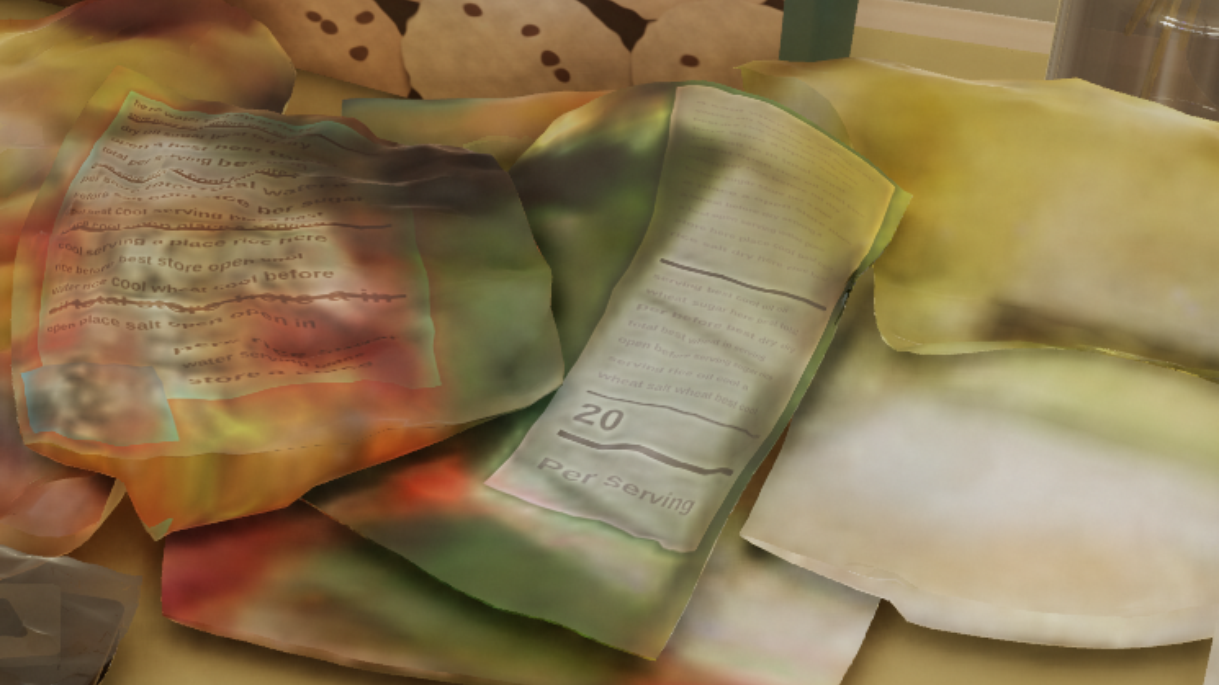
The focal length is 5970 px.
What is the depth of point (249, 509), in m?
1.516
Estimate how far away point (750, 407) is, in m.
1.543
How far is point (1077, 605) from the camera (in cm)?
152.1
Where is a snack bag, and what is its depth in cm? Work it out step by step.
Pixel: (223, 236)
Opposite edges: (13, 275), (547, 395)
Span in the image = sqrt((547 - 13)^2 + (395 - 275)^2) = 547 px
Real span ≈ 14.0 cm
Depth = focal length * real span / span in the image = 5970 * 14.0 / 547 = 152.8 cm
